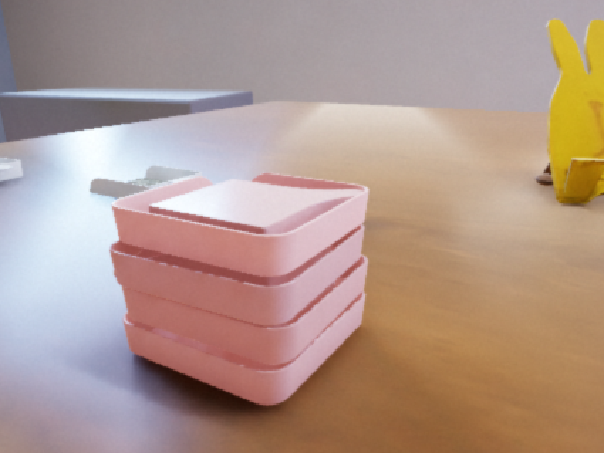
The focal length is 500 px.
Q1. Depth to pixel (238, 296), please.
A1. 12.5 centimetres.

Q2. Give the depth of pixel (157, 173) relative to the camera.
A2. 38.0 centimetres.

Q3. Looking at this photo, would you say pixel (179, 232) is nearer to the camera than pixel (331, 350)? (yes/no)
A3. Yes.

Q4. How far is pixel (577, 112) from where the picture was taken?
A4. 36.2 centimetres.

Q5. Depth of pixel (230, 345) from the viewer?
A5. 13.4 centimetres.

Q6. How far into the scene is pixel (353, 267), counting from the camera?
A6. 17.7 centimetres.

